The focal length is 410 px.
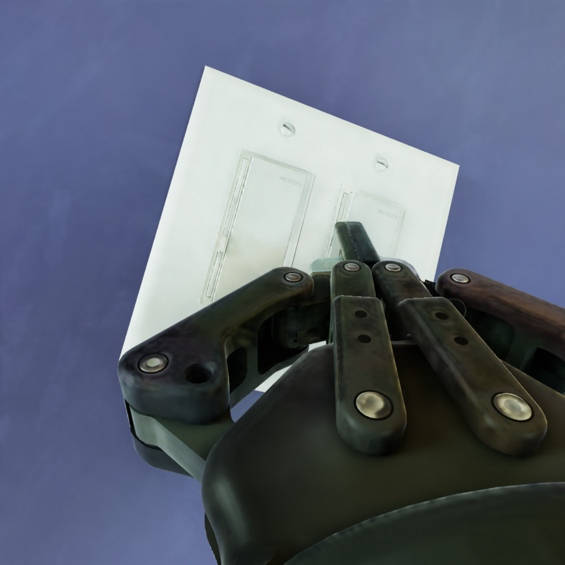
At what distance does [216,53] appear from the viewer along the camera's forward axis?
0.177 meters

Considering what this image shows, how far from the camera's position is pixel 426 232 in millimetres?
194

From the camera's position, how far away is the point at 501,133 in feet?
0.718

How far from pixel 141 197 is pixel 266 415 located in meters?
0.120

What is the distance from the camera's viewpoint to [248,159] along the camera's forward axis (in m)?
0.173

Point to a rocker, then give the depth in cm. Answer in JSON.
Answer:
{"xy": [275, 224], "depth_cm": 17.4}

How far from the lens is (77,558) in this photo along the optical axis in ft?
0.512

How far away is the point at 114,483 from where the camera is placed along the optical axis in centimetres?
16.1

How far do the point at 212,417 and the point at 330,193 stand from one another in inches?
4.91

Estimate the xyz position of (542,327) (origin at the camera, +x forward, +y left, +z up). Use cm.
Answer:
(10.3, -6.5, -1.1)

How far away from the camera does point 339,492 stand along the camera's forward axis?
0.213ft

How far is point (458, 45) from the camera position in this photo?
0.213 m

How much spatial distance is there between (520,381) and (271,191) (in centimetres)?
11.7

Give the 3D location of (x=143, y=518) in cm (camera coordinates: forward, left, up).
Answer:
(16.3, 5.5, -9.3)

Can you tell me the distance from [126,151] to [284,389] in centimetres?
12.7

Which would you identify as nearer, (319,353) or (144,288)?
(319,353)

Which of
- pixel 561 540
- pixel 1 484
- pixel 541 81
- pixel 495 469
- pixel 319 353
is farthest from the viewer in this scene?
pixel 541 81

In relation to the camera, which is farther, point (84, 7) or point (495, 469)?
point (84, 7)
